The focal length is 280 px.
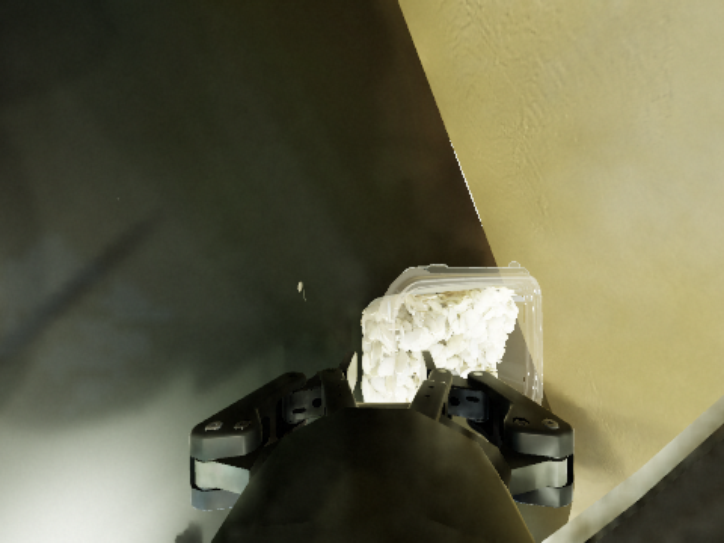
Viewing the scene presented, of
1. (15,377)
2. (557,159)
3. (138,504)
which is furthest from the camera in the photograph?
(557,159)

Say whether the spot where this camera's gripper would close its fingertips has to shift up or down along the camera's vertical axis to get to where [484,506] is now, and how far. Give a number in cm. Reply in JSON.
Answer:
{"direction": "up", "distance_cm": 2.3}

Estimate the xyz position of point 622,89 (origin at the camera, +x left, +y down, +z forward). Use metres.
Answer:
(-0.172, -0.119, 0.163)

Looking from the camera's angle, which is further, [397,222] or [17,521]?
[397,222]

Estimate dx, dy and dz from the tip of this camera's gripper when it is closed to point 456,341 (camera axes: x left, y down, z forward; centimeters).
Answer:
(-6.2, -0.6, 3.3)

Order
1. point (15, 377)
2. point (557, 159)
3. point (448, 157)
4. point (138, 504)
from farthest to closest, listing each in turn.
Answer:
point (448, 157) > point (557, 159) > point (138, 504) > point (15, 377)

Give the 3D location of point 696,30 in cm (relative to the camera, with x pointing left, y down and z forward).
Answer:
(-18.2, -13.0, 12.9)

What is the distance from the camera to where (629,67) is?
6.11 inches

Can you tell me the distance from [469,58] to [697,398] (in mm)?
380

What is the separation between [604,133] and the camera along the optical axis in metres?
0.181

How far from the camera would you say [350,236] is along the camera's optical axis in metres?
0.222

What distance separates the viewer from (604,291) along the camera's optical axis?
9.60 inches

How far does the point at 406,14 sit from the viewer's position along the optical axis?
9.51 inches

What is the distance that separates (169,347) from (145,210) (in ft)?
0.240

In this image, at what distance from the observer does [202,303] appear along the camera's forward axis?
0.574 feet

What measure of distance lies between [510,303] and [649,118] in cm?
17.2

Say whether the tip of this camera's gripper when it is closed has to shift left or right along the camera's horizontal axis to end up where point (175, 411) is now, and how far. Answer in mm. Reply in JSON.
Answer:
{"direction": "left", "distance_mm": 121}

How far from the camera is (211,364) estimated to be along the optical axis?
178mm

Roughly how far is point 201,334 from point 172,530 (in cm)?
10.7

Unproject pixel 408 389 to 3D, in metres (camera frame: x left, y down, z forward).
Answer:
(-0.044, 0.101, 0.239)

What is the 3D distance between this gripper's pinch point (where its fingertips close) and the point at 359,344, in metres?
0.035

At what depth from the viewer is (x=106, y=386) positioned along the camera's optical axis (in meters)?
0.156

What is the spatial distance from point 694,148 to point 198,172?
301 millimetres

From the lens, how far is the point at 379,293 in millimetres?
237

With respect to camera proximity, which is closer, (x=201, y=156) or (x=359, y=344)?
(x=201, y=156)

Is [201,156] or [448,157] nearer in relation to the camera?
[201,156]

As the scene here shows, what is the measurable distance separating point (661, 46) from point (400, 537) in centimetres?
25.9
